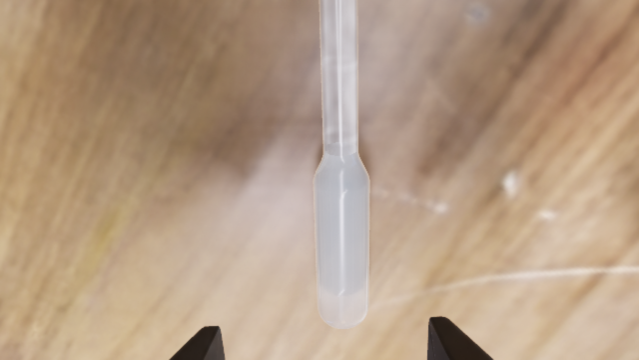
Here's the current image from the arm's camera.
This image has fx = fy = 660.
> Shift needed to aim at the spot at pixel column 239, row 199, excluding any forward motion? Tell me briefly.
Go 0.019 m to the left and 0.008 m up.
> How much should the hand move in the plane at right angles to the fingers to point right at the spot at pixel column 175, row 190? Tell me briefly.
Shift it 0.033 m to the left and 0.010 m up.
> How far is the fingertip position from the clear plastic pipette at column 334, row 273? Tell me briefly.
The gap is 0.028 m.
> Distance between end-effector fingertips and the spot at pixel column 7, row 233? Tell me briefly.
About 0.083 m.
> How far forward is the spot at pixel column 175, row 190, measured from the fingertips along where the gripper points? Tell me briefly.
0.040 m or so.
